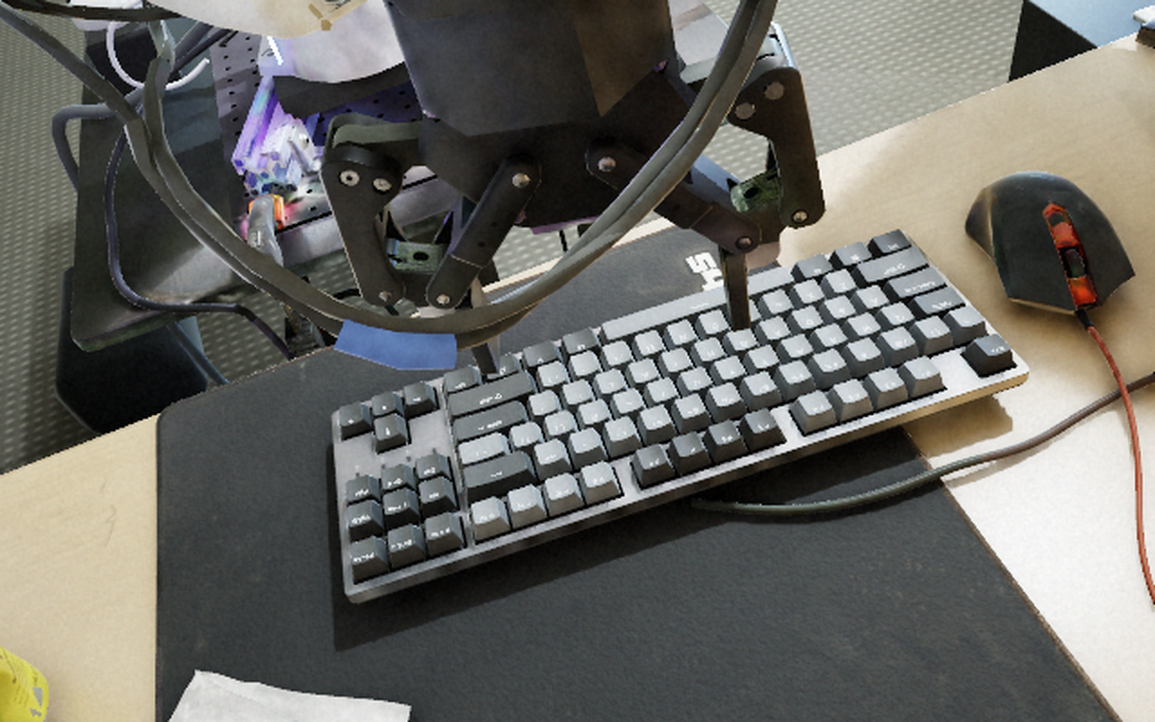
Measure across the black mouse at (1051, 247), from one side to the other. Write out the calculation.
Real size ~ 7.2 cm
Edge pixels: (1001, 281), (1104, 212)
Apparent size = sqrt((1104 - 1001)**2 + (281 - 212)**2) = 124 px
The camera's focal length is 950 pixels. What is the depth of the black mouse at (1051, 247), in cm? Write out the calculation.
Distance from the camera = focal length * real size / apparent size = 950 * 7.2 / 124 = 55.2 cm
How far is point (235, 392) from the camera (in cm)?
60.9
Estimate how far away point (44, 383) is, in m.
1.840
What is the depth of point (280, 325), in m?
1.830
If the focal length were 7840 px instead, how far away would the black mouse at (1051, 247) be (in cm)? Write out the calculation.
Distance from the camera = focal length * real size / apparent size = 7840 * 7.2 / 124 = 455.2 cm
